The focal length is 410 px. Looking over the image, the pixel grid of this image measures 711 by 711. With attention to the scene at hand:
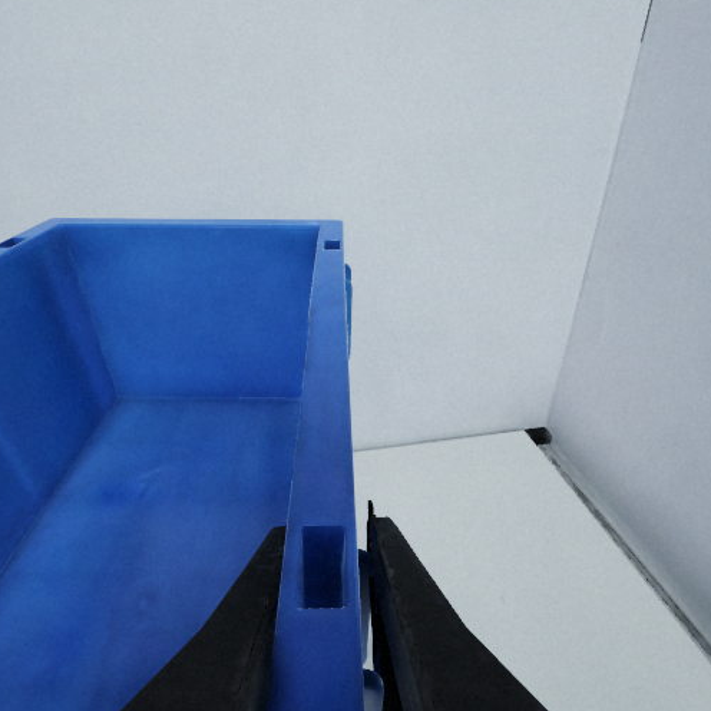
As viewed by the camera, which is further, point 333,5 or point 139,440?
point 333,5

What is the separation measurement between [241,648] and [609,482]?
55.9 cm

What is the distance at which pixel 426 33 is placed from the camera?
32.1 cm

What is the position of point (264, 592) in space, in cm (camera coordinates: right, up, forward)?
(-1.5, -3.5, 6.7)

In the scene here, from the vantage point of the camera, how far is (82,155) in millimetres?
317

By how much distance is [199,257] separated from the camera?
200 mm

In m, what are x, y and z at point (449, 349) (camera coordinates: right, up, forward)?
(0.109, 0.017, 0.508)

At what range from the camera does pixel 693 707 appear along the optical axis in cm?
36.0

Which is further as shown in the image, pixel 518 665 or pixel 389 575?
pixel 518 665

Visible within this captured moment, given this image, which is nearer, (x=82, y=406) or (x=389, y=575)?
(x=389, y=575)

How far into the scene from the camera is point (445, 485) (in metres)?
0.520

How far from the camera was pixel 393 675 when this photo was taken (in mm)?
78

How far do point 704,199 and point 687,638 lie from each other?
14.31 inches

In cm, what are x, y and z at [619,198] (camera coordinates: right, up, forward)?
(26.8, 16.8, 42.1)

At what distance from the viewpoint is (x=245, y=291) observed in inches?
8.37

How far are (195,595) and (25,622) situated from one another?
60 millimetres

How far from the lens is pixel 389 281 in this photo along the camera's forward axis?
44.2 centimetres

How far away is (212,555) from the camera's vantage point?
18.0 cm

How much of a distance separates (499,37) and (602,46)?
0.339 ft

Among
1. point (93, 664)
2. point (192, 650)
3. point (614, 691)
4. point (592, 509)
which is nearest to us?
point (192, 650)

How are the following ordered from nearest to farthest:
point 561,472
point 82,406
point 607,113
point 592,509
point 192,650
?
point 192,650 → point 82,406 → point 607,113 → point 592,509 → point 561,472

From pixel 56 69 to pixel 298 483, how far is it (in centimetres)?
39.7

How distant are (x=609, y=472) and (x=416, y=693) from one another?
548mm
